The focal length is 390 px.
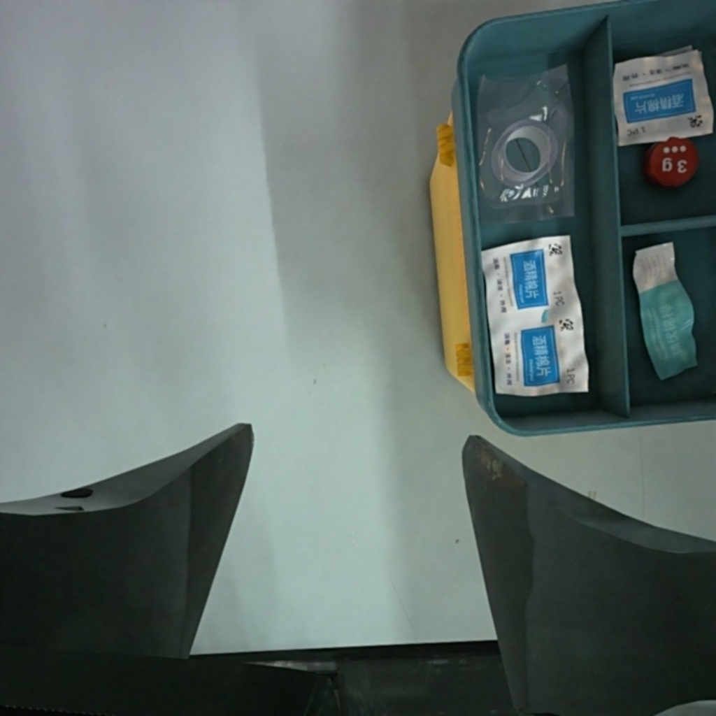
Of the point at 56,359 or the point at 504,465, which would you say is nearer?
the point at 504,465

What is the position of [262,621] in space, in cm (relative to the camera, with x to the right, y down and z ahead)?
(-10.4, 28.6, 42.5)

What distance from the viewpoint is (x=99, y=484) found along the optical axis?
8.1 centimetres

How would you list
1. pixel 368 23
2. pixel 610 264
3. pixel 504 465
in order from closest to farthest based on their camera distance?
1. pixel 504 465
2. pixel 610 264
3. pixel 368 23

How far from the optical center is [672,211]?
0.23 m

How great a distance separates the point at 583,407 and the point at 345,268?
244mm

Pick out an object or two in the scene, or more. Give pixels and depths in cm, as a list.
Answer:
- small teal white packet (672,347): 22.6 cm
- clear plastic bag (514,179): 21.3 cm

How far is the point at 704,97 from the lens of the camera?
0.21 metres

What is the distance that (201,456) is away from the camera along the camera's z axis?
104 mm

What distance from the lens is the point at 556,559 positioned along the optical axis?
8.0cm

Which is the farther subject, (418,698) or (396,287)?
(418,698)

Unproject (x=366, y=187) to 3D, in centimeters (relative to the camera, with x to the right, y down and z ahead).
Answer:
(0.8, -16.6, 38.2)

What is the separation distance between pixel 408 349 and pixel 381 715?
39.7cm

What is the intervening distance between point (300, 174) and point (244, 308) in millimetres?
143

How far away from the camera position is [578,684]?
0.236 ft

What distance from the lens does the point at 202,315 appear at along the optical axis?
1.310 ft

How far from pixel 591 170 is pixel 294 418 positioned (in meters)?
0.32

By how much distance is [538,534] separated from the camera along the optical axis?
3.47 inches
